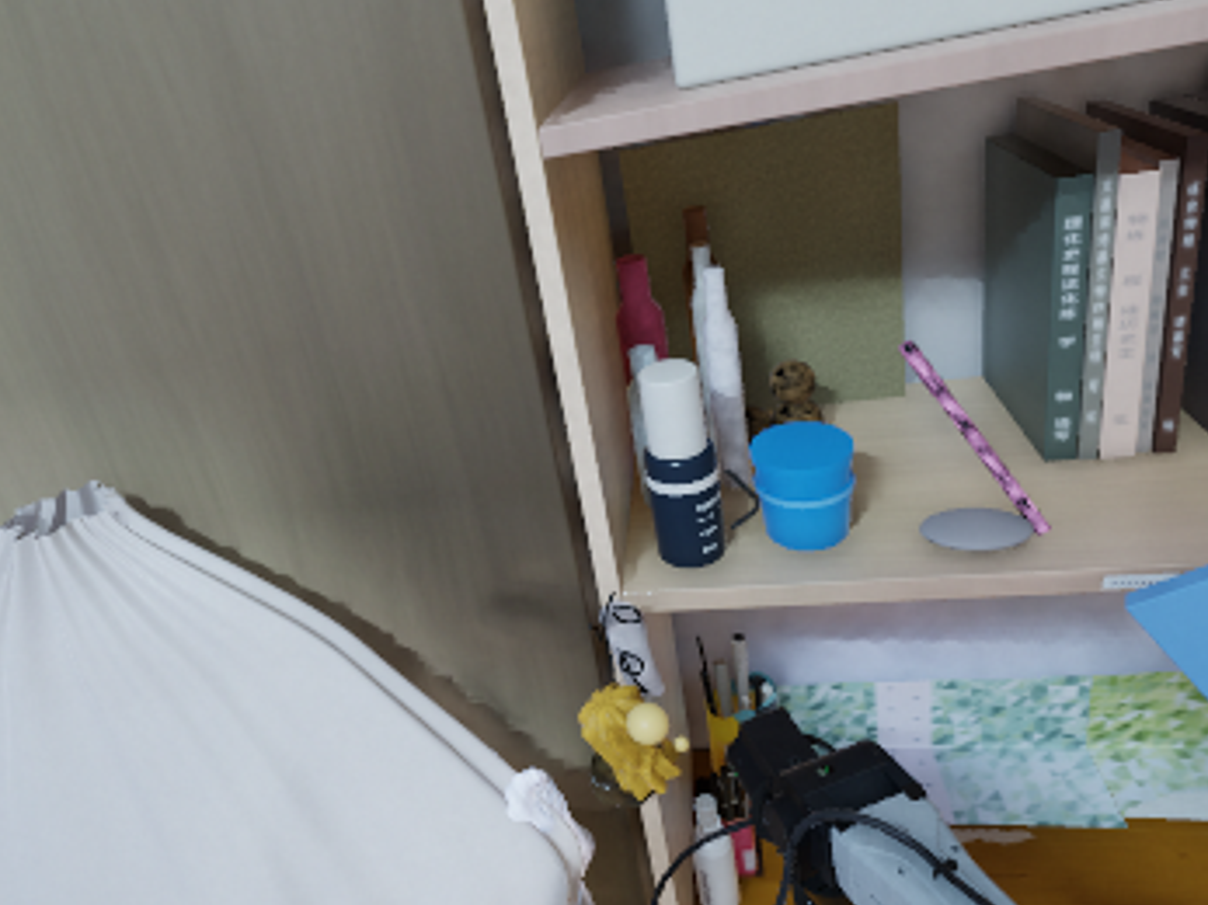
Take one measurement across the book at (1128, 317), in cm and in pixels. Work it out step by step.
True span ≈ 22.1 cm
Opposite edges: (1119, 455), (1140, 160)
Span in pixels = √((1140 − 1119)² + (455 − 160)²) = 296 px
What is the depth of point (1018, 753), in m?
1.00
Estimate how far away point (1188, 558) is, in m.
0.57
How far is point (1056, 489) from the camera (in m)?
0.66
